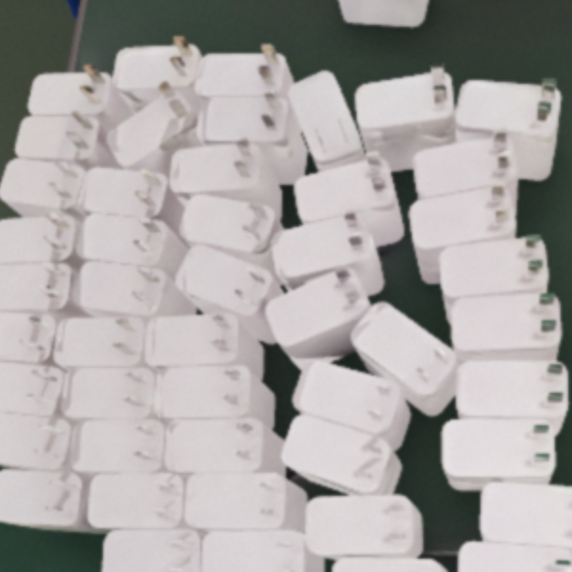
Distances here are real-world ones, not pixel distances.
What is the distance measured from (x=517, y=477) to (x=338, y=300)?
0.402 ft

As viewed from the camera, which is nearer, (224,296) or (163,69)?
(224,296)

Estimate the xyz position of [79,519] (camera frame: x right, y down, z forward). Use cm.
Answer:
(-10.5, 11.8, 43.7)

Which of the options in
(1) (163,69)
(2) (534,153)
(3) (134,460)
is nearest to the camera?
(3) (134,460)

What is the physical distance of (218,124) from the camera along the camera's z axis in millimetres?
494

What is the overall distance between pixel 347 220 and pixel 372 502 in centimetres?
14.1

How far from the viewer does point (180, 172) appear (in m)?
0.489

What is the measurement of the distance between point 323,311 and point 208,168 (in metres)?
0.107

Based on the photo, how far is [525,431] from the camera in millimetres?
399

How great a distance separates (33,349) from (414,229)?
211 millimetres

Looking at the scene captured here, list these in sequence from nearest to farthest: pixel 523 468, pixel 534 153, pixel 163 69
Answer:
pixel 523 468 → pixel 534 153 → pixel 163 69

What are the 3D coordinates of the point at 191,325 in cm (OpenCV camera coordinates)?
(-4.9, 2.0, 45.6)

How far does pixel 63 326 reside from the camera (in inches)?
18.63

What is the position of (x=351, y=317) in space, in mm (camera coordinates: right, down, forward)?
(33, 16, 438)

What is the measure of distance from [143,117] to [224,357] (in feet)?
0.500

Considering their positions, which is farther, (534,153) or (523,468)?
(534,153)

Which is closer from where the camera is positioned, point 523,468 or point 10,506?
point 523,468

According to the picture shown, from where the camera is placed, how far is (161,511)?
410mm

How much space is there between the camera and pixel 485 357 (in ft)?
1.407

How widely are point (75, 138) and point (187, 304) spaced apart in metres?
0.110

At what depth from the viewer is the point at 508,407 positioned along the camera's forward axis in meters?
0.404

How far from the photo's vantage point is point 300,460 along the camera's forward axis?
41.8cm

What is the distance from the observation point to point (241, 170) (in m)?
0.472
